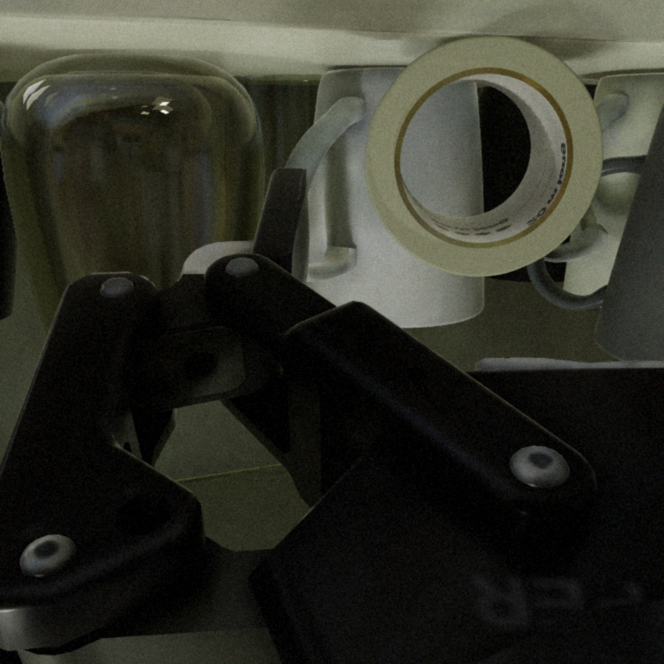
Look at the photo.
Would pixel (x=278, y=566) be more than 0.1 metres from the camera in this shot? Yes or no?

No

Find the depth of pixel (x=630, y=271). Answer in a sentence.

Measured from the camera, pixel (x=630, y=271) is 0.26 metres away.

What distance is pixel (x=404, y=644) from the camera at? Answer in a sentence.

The distance between the lens and pixel (x=404, y=644) is 0.07 metres.

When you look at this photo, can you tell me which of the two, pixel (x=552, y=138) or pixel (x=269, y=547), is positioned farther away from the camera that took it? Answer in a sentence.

When pixel (x=552, y=138) and pixel (x=269, y=547) are compared by camera distance, the farther is pixel (x=269, y=547).

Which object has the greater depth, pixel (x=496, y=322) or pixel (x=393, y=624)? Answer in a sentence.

For pixel (x=496, y=322) versus pixel (x=393, y=624), the deeper object is pixel (x=496, y=322).

